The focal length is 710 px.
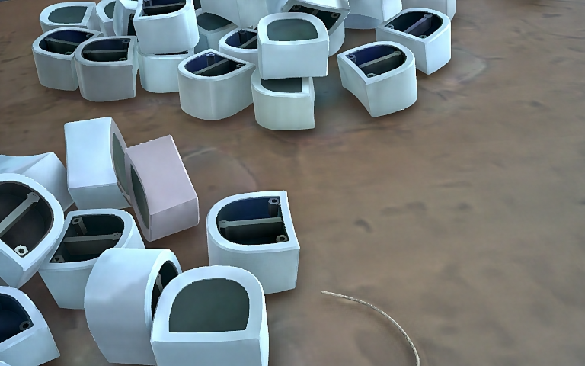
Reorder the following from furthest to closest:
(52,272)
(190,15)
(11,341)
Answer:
(190,15) > (52,272) > (11,341)

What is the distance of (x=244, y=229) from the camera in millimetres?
352

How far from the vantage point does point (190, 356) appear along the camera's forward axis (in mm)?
302

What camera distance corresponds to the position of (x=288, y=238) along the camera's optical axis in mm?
342

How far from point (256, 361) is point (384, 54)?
0.857 ft

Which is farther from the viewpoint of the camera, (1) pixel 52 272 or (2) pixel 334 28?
(2) pixel 334 28

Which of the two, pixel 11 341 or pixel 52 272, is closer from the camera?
pixel 11 341

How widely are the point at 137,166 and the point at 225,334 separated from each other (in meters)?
0.12

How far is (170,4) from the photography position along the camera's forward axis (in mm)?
509

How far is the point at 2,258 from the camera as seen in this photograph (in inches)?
12.89

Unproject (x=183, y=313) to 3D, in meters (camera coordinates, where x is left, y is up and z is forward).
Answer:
(0.047, -0.056, 0.310)

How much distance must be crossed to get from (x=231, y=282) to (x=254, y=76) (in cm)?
18.7

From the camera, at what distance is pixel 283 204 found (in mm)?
361

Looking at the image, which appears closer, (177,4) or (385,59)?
(385,59)

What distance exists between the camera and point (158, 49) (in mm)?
502

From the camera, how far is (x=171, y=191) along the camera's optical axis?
14.49 inches

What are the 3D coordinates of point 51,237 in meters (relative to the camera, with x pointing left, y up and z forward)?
(0.115, -0.026, 0.339)

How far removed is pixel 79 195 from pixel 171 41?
6.27 inches

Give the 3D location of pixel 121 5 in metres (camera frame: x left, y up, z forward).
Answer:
(0.129, 0.133, 0.537)

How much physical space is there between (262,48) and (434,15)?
5.70 inches

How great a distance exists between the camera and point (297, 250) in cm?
33.7

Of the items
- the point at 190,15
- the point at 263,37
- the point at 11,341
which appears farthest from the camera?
the point at 190,15

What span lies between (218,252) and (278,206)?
0.143ft
